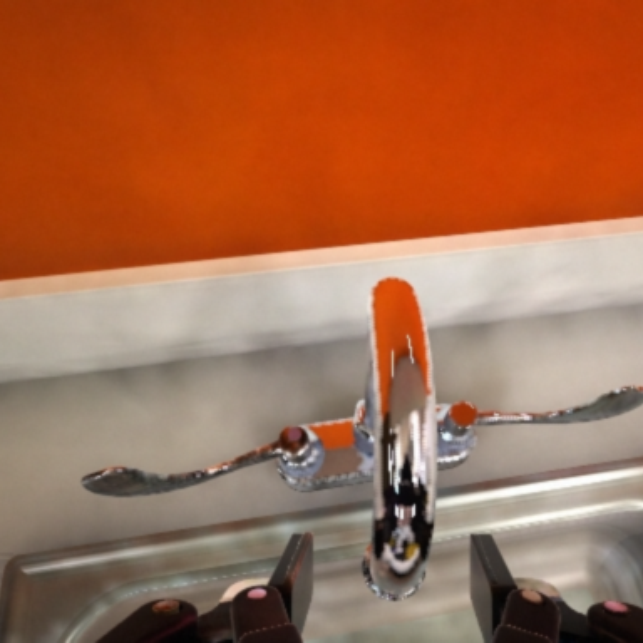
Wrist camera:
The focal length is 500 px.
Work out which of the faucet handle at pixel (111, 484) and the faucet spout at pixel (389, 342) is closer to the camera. the faucet spout
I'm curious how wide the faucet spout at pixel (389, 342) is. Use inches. 0.6 in
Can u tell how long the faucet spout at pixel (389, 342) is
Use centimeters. 9.2 cm
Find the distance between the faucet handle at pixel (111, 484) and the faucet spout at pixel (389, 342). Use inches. 7.5 in
